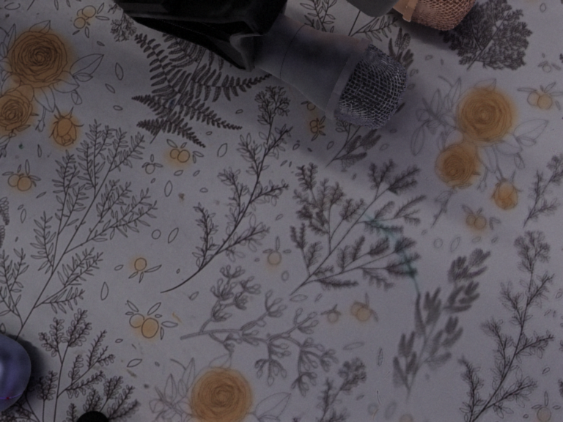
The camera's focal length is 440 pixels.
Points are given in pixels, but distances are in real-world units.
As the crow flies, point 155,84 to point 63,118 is 6.8 centimeters.
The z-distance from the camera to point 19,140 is 30.3 centimeters.
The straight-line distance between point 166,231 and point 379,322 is 15.5 centimeters.
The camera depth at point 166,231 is 29.7 centimeters.
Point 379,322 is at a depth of 29.1 centimeters.
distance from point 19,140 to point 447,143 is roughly 29.6 centimeters
